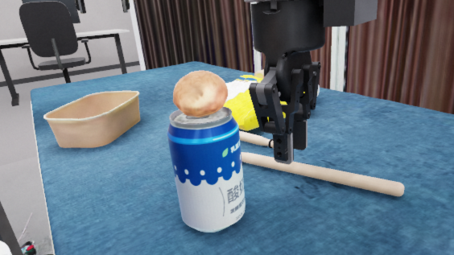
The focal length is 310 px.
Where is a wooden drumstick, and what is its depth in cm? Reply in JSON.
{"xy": [247, 136], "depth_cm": 48.4}
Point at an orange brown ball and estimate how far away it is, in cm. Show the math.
Location: (198, 92)
Edges: (173, 94), (227, 94)
Size in pixels = 227 - 173 = 54 px
True size: about 4.6 cm
Depth = focal length * true size / size in pixels = 310 * 4.6 / 54 = 26.4 cm
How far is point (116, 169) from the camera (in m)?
0.437
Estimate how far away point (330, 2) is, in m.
0.250
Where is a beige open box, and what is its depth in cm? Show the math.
Location: (71, 122)
Edges: (55, 137), (139, 101)
Size in pixels = sqrt((139 - 55)^2 + (137 - 101)^2) = 91 px
True size: about 15.7 cm
Depth = focal length * true size / size in pixels = 310 * 15.7 / 91 = 53.5 cm
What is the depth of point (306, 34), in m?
0.291
